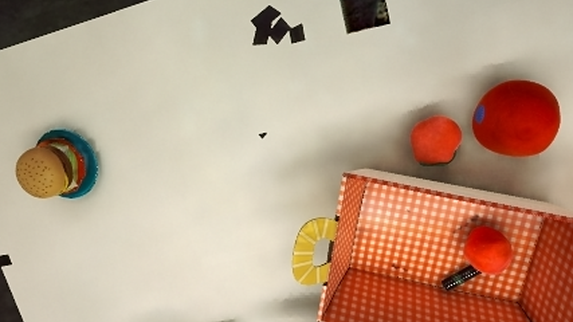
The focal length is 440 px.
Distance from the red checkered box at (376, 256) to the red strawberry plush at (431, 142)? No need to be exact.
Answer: 17 cm
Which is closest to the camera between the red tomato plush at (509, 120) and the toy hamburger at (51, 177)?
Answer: the red tomato plush
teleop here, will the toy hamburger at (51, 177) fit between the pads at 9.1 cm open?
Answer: yes
